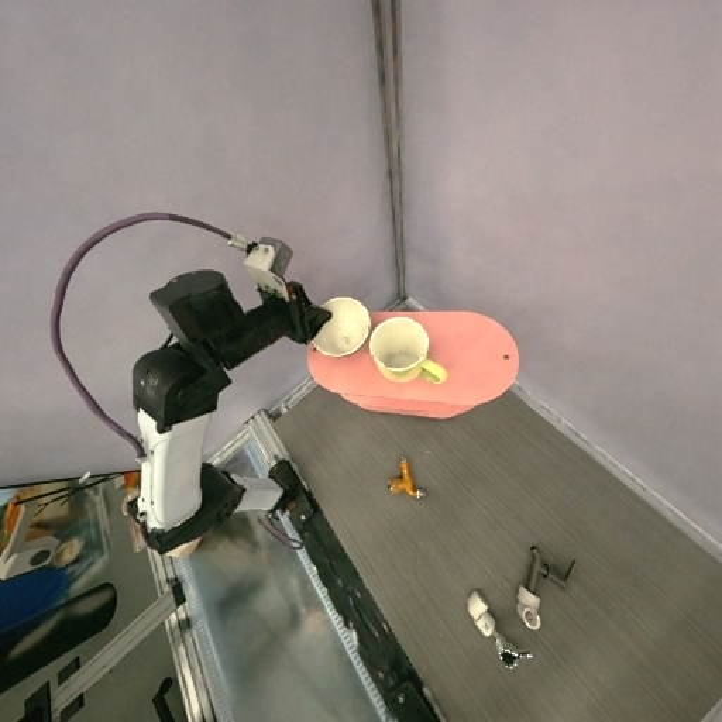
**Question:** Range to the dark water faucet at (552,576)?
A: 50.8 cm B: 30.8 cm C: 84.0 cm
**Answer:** A

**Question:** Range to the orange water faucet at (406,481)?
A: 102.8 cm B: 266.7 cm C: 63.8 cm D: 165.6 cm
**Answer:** C

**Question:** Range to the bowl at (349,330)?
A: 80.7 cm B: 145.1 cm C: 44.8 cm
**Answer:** C

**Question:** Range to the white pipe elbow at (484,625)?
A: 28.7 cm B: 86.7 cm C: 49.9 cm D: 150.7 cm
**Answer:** C

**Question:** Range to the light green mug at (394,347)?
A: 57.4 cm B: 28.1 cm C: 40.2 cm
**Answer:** C

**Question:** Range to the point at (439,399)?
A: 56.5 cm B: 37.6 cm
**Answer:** B

